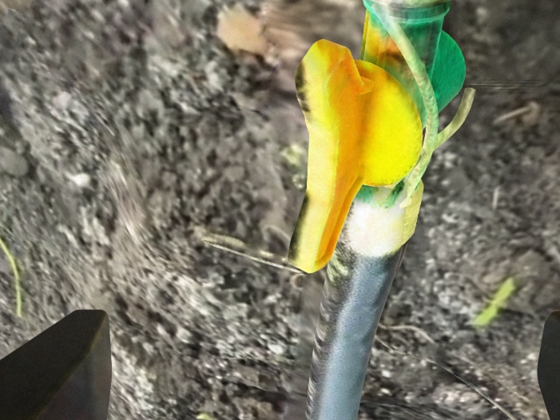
Find the difference in distance from the camera, the spot at pixel column 169, row 69 versus the spot at pixel column 412, row 195.
2.1 inches
Which is closer to where the photo was taken from, the spot at pixel column 441, row 156 or the spot at pixel column 172, row 397?
The spot at pixel column 441, row 156
For the spot at pixel column 85, row 223 and the spot at pixel column 331, row 12, whose distance to the camera is larger?
The spot at pixel column 85, row 223
Quick sanity check: the spot at pixel column 371, row 338 more than 8 inches out from the camera? Yes or no?
Yes
How much is the distance from the spot at pixel column 172, row 397 to the spot at pixel column 371, row 338?
7.4 inches
